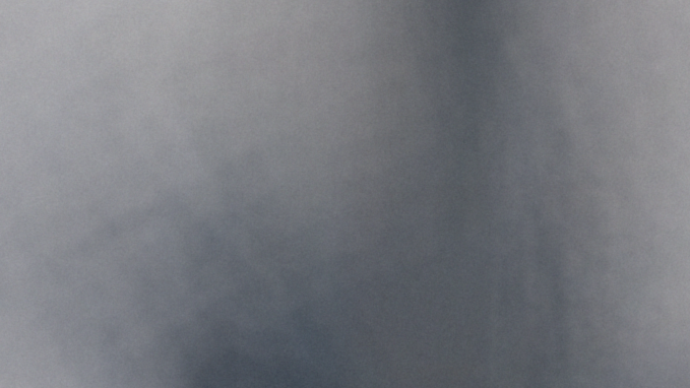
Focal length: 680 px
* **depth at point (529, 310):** 9 cm
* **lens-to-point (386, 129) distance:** 9 cm
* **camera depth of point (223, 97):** 9 cm
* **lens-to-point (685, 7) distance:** 8 cm
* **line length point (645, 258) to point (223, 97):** 6 cm
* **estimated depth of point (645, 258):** 9 cm
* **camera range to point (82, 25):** 8 cm
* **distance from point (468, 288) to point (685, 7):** 4 cm
